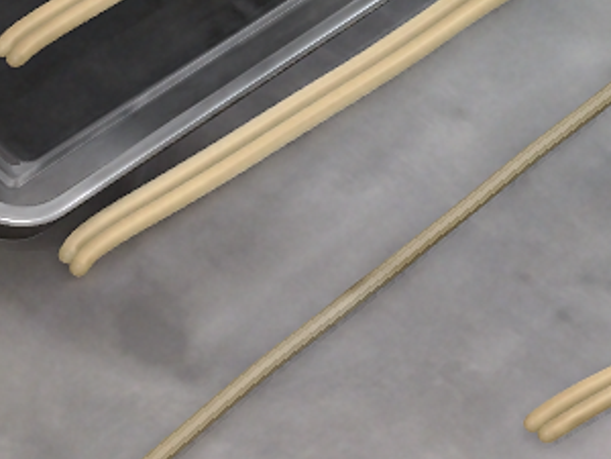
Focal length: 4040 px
**Question:** distance from camera to the long pale dough strand at x=442, y=225?
**Answer:** I'd estimate 221 centimeters.

**Question:** Measure the straight-line distance from the point at x=145, y=202 to the long pale dough strand at x=442, y=225.
**Answer:** It's about 16 centimeters.

**Question:** how far away is the point at x=290, y=337 from the camera in this shot
**Answer:** That's 215 centimeters.

**Question:** The point at x=438, y=25 is how far from the camera?
**Answer:** About 230 centimeters.

**Question:** Where along the depth axis is the point at x=310, y=11, counting from the camera?
**Answer:** It's 231 centimeters away.

**Question:** Quick one: depth of the point at x=422, y=29?
**Answer:** The camera is 230 centimeters from the point at x=422, y=29.

**Question:** In three-dimensional space, how far apart are the point at x=290, y=337 and the point at x=341, y=307?
**Answer:** It's about 4 centimeters.

